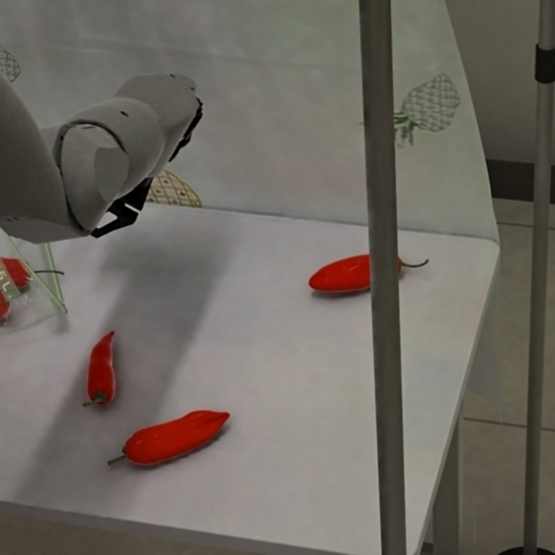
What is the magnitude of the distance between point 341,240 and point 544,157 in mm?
298

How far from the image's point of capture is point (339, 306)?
233.0 cm

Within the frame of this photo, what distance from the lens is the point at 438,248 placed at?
241.3 cm

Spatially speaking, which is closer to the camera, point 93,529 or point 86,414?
point 86,414

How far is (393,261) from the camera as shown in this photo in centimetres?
134.9

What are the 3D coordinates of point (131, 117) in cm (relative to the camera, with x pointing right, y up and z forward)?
(-16.2, 17.7, 196.4)

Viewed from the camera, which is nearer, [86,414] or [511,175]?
[86,414]

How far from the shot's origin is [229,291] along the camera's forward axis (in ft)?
7.771

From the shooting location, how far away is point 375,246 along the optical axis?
4.394 ft

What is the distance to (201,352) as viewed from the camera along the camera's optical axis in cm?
227.4

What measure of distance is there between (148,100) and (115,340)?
14.71 inches

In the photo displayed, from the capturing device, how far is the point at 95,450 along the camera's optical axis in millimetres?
2143

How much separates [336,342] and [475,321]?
0.601 feet

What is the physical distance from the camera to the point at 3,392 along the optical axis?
2.238 metres

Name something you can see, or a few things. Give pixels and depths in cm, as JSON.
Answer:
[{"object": "red pepper", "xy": [334, 281], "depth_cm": 231.9}]

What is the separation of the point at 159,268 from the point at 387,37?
122.3cm

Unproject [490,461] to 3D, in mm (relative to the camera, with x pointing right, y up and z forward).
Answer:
(377, -326, 3139)

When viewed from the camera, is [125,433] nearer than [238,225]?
Yes
